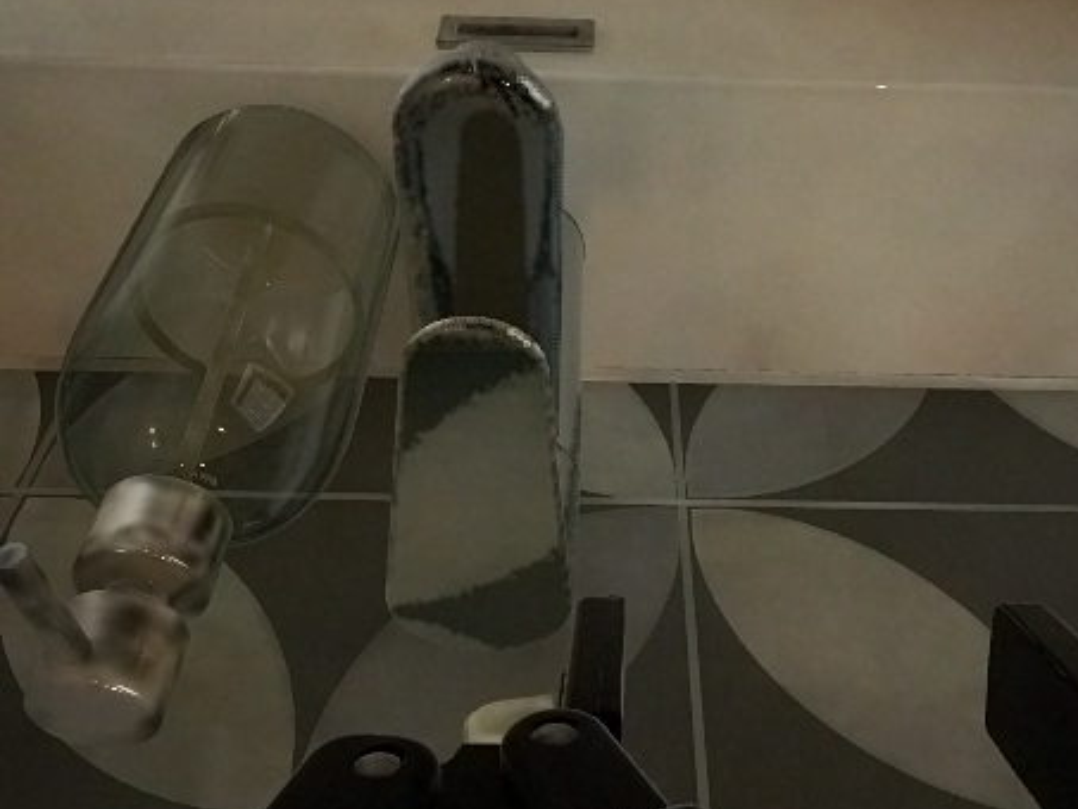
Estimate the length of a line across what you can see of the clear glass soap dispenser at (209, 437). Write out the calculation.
True size ≈ 6.9 cm
Edges: (62, 363), (320, 493)
Size in pixels = √((320 - 62)² + (493 - 363)²) = 289 px
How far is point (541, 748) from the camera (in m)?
0.111
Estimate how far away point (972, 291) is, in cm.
38.3
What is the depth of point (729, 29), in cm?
34.8
